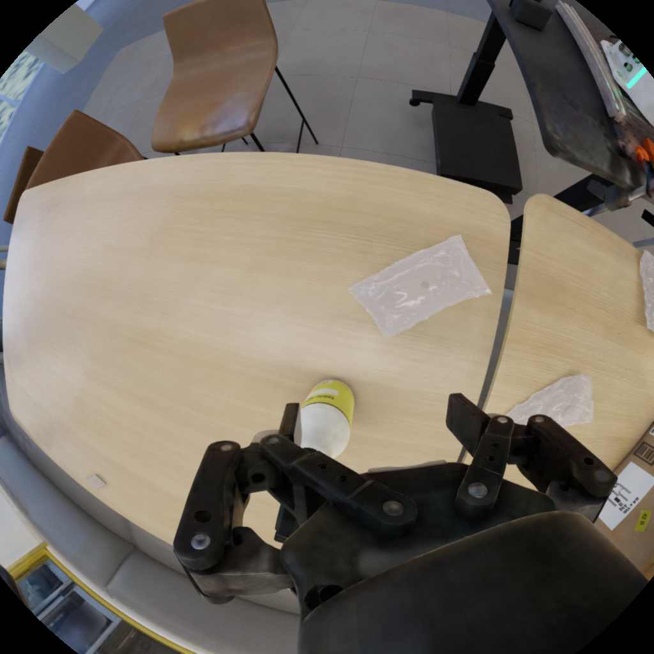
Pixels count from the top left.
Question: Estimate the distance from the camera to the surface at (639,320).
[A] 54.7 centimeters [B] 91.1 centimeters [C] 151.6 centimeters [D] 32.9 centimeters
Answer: D

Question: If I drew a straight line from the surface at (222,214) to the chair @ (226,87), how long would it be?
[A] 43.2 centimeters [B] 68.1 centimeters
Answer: B

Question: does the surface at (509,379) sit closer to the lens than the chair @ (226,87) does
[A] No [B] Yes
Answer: B

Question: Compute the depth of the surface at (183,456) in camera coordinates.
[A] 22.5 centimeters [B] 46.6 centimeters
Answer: B

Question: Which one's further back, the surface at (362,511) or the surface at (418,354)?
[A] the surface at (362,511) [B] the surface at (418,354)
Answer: B

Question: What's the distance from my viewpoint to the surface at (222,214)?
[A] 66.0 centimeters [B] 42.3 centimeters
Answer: B

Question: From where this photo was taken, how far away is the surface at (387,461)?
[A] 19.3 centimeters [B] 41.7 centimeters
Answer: B

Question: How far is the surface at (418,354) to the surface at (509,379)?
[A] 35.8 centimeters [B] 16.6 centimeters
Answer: B

